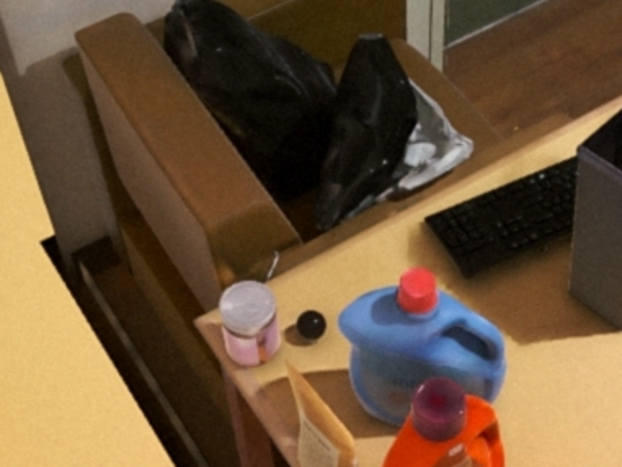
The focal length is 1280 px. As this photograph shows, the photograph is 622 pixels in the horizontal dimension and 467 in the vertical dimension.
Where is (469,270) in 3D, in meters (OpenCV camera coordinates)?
(0.257, 0.060, 2.072)

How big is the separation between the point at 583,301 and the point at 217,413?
107.4 cm

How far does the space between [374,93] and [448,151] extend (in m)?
0.192

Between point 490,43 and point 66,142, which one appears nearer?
point 66,142

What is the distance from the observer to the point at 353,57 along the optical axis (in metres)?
2.293

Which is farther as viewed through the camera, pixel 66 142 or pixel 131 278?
pixel 131 278

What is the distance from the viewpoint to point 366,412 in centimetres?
194.8

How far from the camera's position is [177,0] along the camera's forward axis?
2.400 metres

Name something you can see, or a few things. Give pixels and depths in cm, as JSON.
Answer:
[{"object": "brown paper pouch", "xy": [335, 448], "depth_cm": 175.5}, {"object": "black keyboard", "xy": [493, 237], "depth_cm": 210.7}]

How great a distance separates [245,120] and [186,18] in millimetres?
219

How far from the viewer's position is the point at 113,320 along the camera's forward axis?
2953 mm

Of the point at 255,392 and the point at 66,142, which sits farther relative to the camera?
the point at 66,142

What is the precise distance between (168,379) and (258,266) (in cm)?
75.8

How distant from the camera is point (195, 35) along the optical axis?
91.27 inches

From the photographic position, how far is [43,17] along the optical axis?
2484mm

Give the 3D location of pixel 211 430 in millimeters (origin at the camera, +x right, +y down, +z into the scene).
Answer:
(-218, 431, 2826)

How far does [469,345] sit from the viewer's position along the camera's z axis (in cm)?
181.9

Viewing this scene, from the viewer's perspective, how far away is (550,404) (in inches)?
76.34
